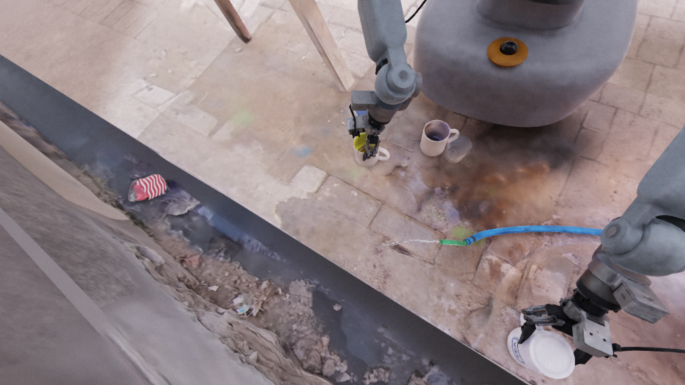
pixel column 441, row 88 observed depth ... 82.3 cm
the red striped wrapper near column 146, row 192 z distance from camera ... 142.8 cm
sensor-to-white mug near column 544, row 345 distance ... 54.7 cm
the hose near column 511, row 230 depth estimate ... 77.0 cm
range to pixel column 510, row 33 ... 70.5 cm
